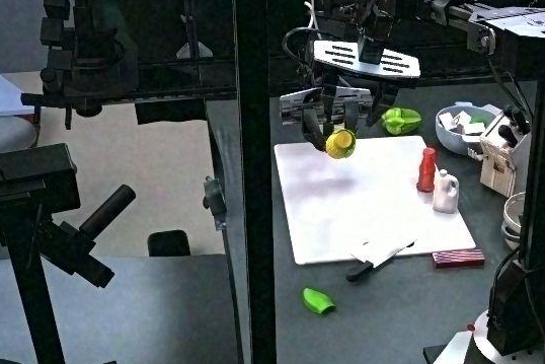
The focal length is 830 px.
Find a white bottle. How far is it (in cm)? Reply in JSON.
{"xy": [449, 195], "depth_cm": 132.0}
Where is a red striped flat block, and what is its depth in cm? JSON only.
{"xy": [437, 260], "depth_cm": 122.6}
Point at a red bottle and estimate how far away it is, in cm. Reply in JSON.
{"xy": [424, 187], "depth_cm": 138.1}
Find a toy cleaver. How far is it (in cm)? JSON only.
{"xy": [390, 247], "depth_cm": 125.4}
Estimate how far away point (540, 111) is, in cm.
81.3
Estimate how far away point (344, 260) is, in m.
1.23
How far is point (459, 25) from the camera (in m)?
0.91
